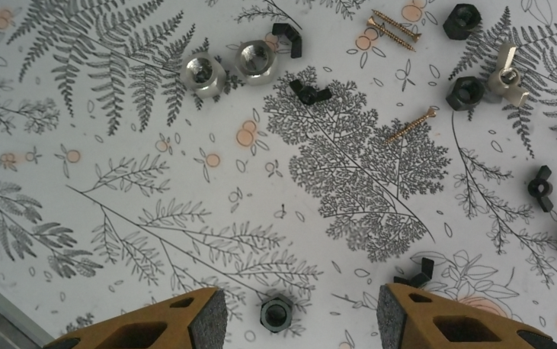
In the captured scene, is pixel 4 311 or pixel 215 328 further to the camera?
pixel 4 311

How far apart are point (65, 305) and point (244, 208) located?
0.398 ft

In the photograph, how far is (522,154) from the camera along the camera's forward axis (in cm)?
16.9

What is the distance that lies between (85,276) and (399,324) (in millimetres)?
193

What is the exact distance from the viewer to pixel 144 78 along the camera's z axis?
20.8cm

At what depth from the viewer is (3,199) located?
20.9cm

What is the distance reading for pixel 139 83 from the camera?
208mm

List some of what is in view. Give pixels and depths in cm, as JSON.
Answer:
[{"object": "black nut", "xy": [265, 308], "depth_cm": 16.7}, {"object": "silver nut", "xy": [260, 49], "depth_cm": 18.9}]

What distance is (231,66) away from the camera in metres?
0.20

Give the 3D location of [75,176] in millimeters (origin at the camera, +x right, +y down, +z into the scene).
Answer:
(-125, 1, 205)

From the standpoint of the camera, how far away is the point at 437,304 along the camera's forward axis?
0.07m

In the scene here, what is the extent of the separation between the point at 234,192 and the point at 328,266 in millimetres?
73

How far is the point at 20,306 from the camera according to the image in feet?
0.65

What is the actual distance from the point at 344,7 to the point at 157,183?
164 millimetres

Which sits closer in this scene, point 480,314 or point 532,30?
point 480,314

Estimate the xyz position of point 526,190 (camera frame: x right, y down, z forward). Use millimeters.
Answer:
(149, 9, 166)

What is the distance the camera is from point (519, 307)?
158mm
